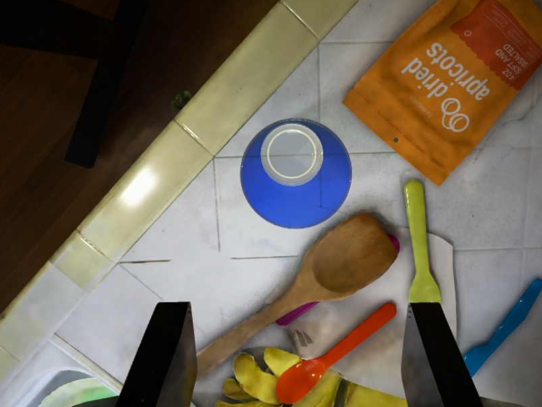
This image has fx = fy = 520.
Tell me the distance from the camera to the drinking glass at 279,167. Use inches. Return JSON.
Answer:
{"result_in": 20.9}
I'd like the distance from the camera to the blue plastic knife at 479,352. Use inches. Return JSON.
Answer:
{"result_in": 22.9}
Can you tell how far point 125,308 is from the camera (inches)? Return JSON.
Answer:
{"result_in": 22.7}
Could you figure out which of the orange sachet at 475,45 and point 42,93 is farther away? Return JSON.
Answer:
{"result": "point 42,93"}
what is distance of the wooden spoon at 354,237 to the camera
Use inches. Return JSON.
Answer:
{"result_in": 21.3}
